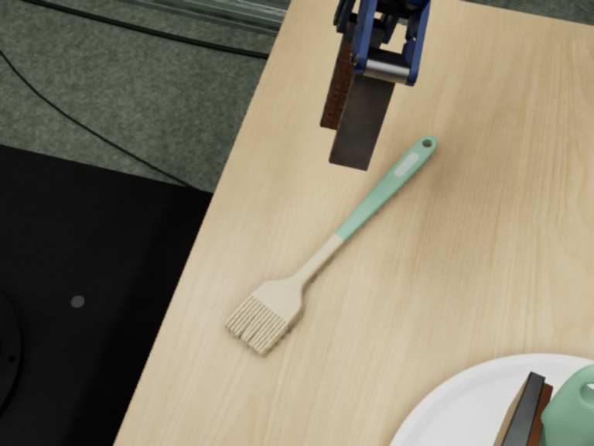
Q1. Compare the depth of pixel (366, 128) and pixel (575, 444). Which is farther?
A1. Pixel (366, 128).

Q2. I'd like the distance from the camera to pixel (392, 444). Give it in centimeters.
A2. About 50.3cm.

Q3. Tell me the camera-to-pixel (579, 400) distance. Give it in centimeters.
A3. About 24.0cm.

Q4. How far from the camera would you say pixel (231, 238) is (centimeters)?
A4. About 59.1cm.

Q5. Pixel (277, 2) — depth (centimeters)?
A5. About 152.8cm.

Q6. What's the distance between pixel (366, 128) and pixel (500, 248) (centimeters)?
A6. About 15.7cm.

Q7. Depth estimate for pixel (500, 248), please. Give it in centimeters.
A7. About 58.4cm.

